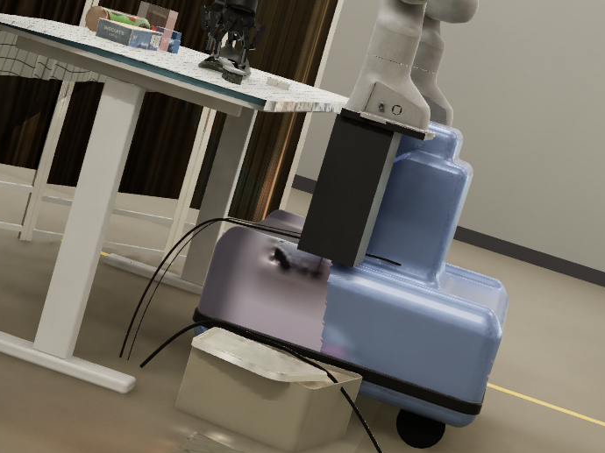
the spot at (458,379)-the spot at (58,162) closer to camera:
The spot at (458,379)
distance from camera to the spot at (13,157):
4.10 m
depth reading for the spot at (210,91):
2.77 m
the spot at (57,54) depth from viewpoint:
2.90 m
